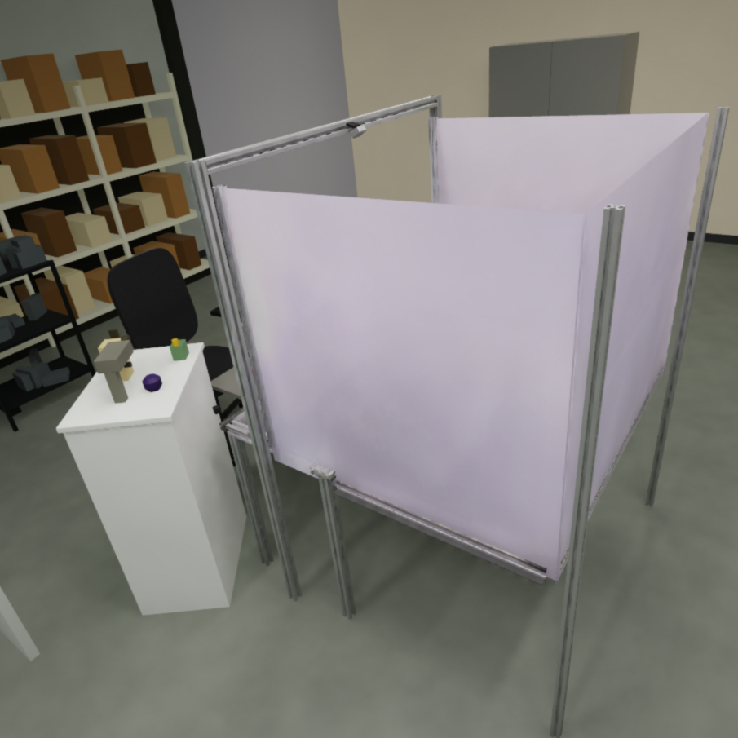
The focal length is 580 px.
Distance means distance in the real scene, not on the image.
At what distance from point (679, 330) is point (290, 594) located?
6.142 ft

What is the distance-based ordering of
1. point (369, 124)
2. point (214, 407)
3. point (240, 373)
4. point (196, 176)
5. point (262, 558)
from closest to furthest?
point (196, 176) < point (240, 373) < point (369, 124) < point (214, 407) < point (262, 558)

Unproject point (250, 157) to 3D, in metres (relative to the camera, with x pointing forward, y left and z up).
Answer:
(1.668, 0.346, 0.617)

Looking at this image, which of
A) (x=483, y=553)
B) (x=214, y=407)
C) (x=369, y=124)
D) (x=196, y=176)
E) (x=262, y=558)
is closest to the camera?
(x=196, y=176)

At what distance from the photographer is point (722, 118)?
1.850 m

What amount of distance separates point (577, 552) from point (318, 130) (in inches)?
58.05

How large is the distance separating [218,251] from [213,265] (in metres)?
0.052

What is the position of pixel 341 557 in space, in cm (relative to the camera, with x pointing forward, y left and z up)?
(212.7, 10.3, -69.2)

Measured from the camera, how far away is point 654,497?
2.659m

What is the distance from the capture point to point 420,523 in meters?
1.774

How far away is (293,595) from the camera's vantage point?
237.7 cm

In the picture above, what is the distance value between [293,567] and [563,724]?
1081mm

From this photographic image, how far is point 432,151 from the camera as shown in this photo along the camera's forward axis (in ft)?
8.200

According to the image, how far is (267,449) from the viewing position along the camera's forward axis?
2024mm

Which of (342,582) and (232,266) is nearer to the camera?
(232,266)

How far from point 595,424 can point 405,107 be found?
5.082ft

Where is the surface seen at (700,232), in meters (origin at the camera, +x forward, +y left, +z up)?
(2.046, -1.166, 0.480)

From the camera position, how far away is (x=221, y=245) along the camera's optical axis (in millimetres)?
1653

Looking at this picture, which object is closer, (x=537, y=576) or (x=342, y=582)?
(x=537, y=576)

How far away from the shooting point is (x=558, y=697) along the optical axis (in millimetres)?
1768

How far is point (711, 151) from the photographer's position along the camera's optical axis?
75.11 inches

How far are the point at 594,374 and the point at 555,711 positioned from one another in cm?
120.1
